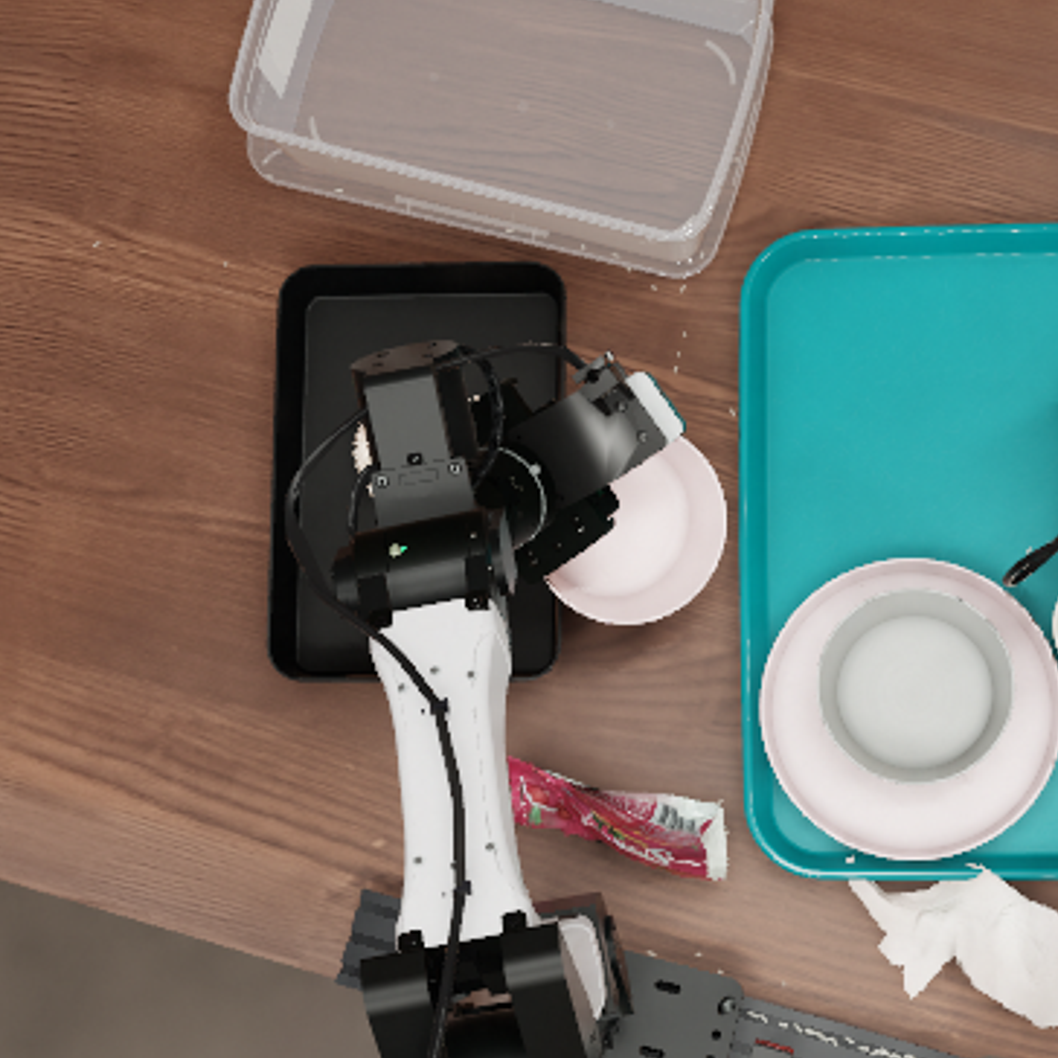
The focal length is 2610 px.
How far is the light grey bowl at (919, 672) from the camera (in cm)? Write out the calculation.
Real span ≈ 11.9 cm
Edge pixels: (915, 587), (915, 784)
Span in the image = 784 − 587 = 197 px
Distance from the camera = focal length × real span ÷ span in the image = 2610 × 11.9 ÷ 197 = 157.7 cm
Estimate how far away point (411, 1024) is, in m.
1.158
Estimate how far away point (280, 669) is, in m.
1.623
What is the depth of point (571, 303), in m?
1.696
